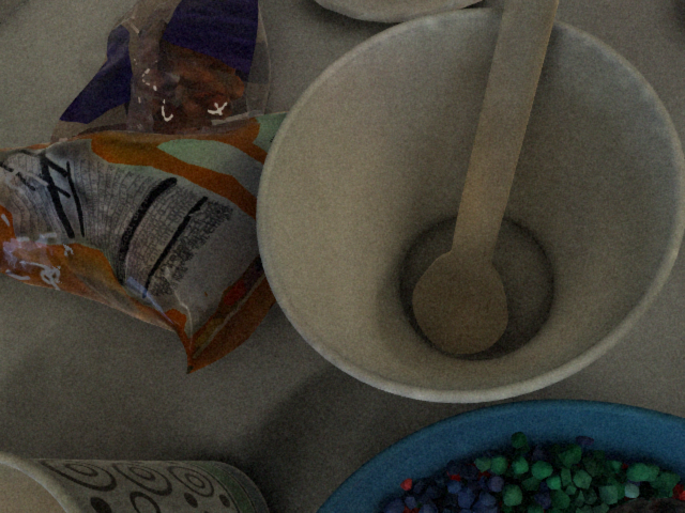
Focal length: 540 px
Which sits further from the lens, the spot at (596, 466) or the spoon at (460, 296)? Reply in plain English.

That would be the spoon at (460, 296).

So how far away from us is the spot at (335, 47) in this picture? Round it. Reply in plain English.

27 cm.

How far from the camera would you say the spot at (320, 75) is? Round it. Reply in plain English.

Somewhere near 13 cm.

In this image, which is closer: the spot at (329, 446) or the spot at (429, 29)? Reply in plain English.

I'd say the spot at (429, 29).

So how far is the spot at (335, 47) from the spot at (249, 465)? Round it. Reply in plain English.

I'd say 20 cm.

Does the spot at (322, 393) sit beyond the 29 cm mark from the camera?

No.

